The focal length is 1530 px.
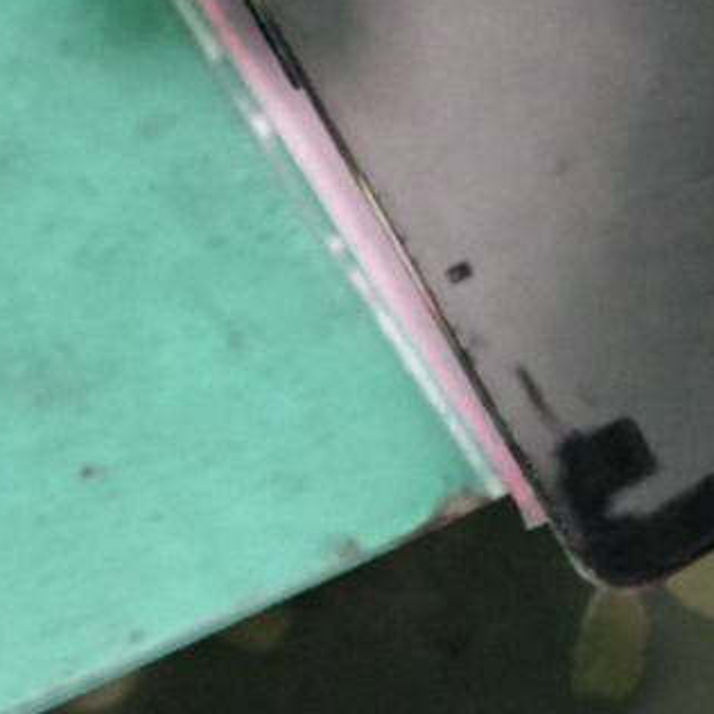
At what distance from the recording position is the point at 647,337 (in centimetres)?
23.4

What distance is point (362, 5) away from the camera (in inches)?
9.25

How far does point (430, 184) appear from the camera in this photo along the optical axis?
0.234 metres

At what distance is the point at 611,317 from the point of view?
23.4 cm

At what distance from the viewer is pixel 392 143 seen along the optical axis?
0.234 metres

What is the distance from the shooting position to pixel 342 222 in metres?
0.241

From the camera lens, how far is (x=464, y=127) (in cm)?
23.5

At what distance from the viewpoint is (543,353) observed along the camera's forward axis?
0.767ft

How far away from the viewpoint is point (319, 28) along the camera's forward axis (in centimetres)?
23.5
